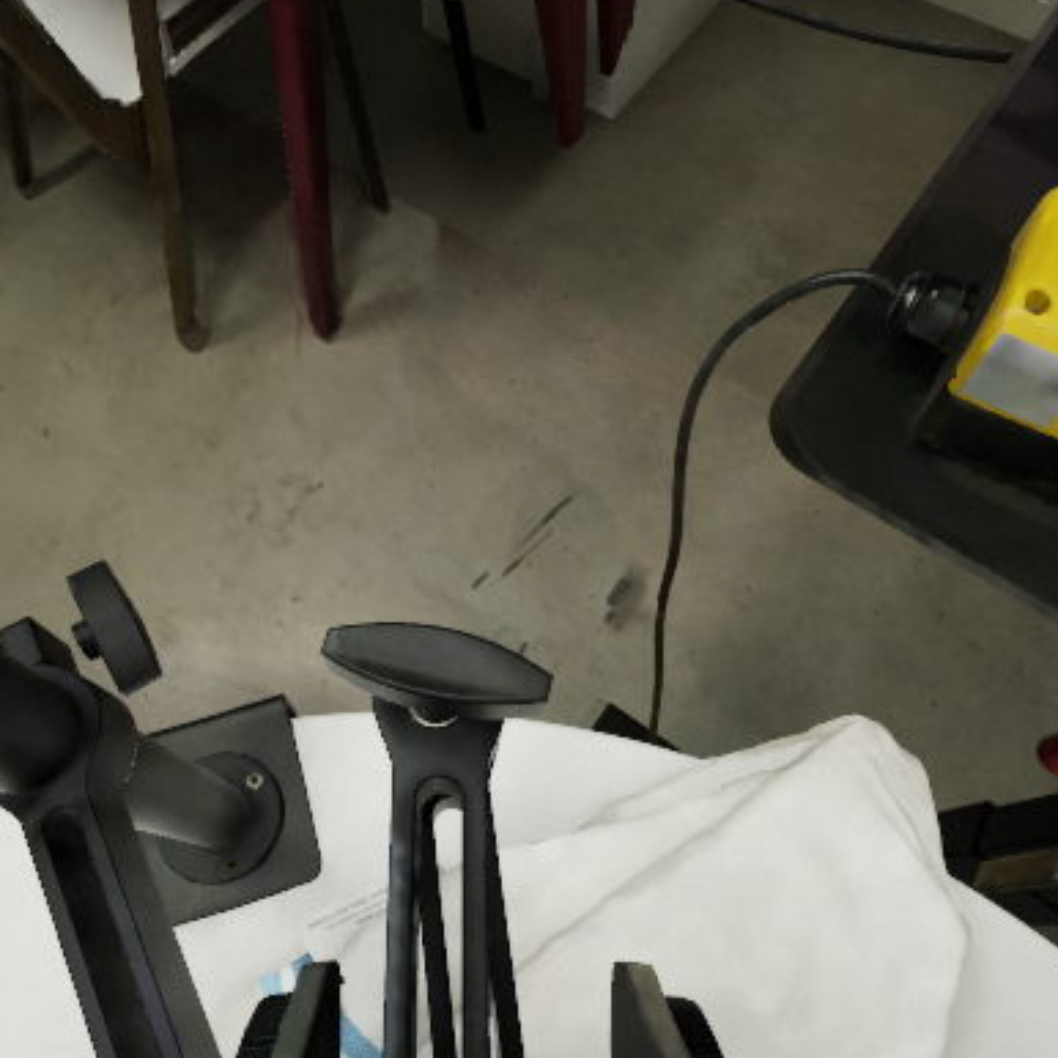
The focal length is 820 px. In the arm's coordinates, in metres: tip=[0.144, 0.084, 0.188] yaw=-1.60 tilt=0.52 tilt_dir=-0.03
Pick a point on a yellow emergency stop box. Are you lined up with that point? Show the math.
Yellow emergency stop box: pixel (1023, 393)
Spot straight below the gripper: (464, 955)
Offset right in the picture ≈ 0.177 m
Offset up in the picture ≈ 0.166 m
Picture right, in the arm's axes = (cos(yaw), sin(yaw)) = (cos(-1.60), sin(-1.60)) = (-0.029, -1.000)
Picture up, in the arm's axes = (-sin(yaw), cos(yaw)) = (1.000, -0.029)
Move = offset right · picture right + offset up · picture up = 0.177 · (-0.029, -1.000) + 0.166 · (1.000, -0.029) = (0.161, -0.182) m
Goal = tip + move = (0.144, 0.084) + (0.161, -0.182) = (0.305, -0.098) m
Length of the move = √(0.161² + (-0.182)²) = 0.243 m
Lined up (within 0.02 m)? 0.243 ≥ 0.02, so no
